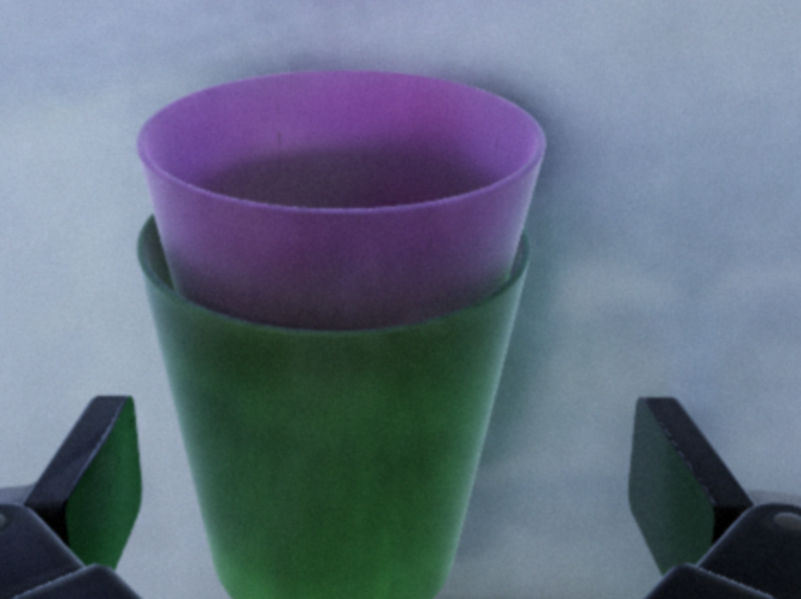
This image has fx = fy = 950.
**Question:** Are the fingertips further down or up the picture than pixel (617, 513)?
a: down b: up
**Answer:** b: up

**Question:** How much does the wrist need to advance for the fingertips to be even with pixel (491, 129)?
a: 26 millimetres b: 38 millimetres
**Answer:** b: 38 millimetres

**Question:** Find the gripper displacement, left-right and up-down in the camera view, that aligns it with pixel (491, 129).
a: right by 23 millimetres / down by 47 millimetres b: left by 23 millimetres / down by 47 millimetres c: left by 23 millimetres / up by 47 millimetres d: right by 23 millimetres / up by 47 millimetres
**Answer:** d: right by 23 millimetres / up by 47 millimetres

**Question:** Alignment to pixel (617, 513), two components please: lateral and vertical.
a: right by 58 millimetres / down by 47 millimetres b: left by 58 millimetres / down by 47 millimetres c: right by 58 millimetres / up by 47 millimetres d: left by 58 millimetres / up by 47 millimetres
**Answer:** a: right by 58 millimetres / down by 47 millimetres

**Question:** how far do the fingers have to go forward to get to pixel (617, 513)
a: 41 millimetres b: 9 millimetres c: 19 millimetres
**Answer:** a: 41 millimetres

